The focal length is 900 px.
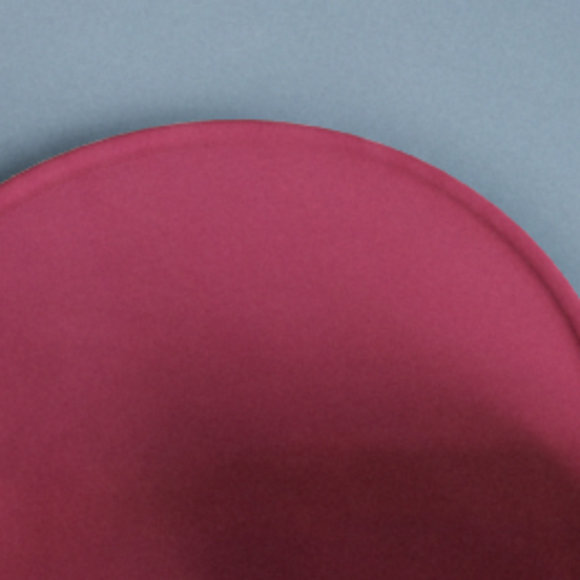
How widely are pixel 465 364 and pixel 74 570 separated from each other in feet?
0.154

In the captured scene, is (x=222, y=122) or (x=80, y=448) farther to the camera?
(x=222, y=122)

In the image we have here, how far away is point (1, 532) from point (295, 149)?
58 mm

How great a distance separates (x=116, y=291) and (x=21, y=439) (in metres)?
0.021

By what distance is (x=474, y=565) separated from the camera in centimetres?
8.7

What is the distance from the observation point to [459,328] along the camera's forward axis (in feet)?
0.334

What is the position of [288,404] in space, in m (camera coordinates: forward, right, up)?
(0.098, 0.000, -0.012)

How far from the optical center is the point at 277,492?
0.092 m

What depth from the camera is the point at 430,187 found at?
113 millimetres

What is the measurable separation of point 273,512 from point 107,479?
0.018 m

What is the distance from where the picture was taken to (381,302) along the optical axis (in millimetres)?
104

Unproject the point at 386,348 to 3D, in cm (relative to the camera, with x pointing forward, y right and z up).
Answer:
(10.1, 1.1, -0.7)

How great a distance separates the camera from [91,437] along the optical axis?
0.097 metres

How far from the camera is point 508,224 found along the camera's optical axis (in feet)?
0.355

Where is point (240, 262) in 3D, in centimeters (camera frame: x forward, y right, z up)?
(10.8, -0.6, 0.3)

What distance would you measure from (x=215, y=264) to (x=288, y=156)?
1.9 cm

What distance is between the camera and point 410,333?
102 mm

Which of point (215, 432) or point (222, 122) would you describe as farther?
point (222, 122)

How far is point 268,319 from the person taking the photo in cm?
10.4

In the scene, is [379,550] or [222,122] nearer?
[379,550]
